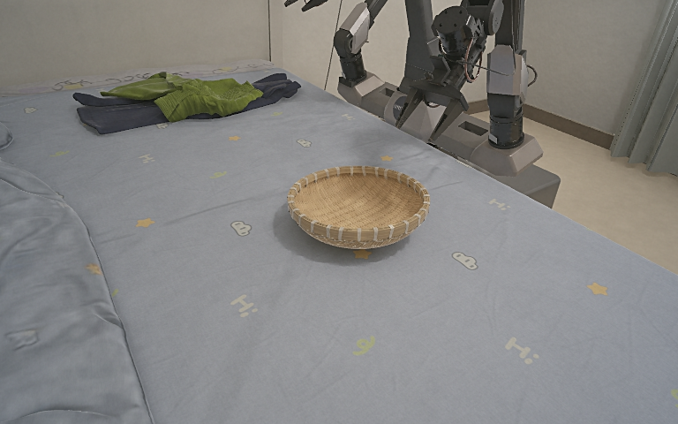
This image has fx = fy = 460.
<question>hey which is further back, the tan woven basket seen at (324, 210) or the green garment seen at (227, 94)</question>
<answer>green garment</answer>
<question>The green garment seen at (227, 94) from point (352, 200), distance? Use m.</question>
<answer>0.73</answer>
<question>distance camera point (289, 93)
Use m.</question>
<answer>1.66</answer>
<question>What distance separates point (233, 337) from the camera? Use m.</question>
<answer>0.68</answer>
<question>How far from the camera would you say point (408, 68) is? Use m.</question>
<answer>1.42</answer>
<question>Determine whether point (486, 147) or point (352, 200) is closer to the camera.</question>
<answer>point (352, 200)</answer>
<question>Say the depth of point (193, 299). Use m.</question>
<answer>0.75</answer>
